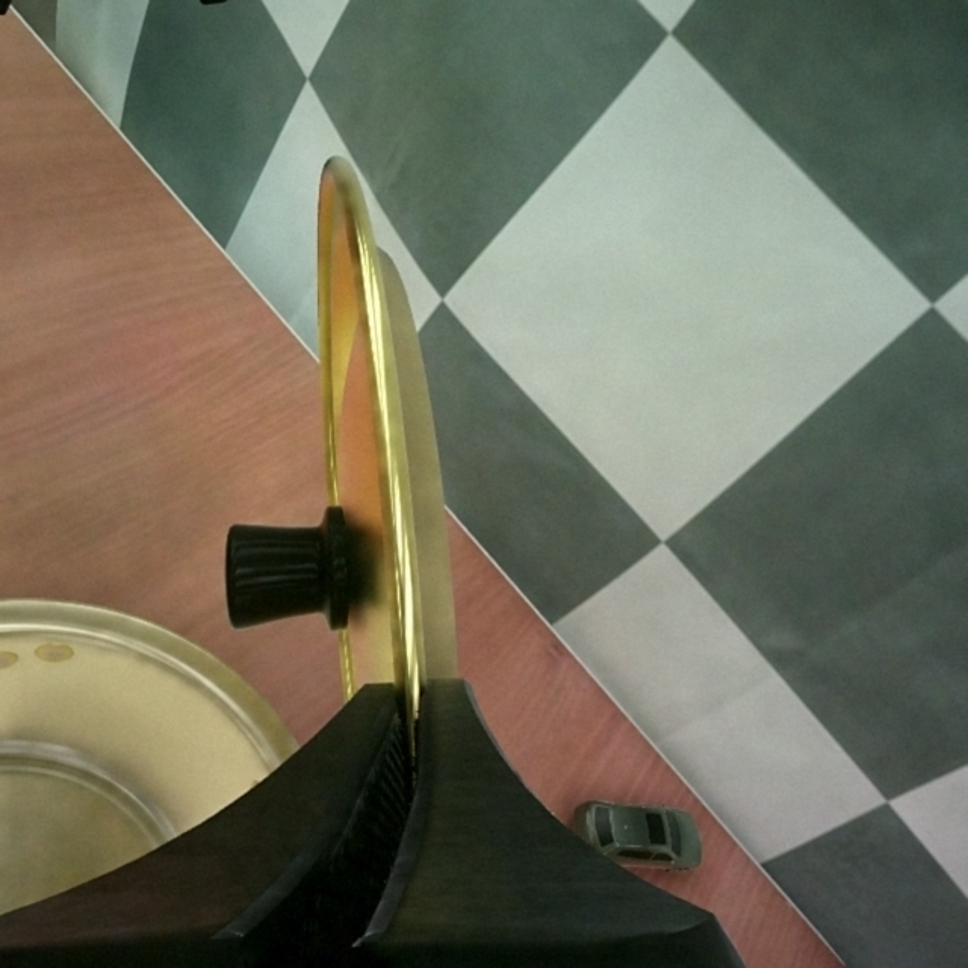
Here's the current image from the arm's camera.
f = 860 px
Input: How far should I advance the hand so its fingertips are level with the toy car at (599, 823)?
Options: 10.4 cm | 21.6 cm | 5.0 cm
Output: 21.6 cm
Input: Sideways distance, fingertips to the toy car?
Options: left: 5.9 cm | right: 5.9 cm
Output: right: 5.9 cm
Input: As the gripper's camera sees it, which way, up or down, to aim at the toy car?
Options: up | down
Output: down
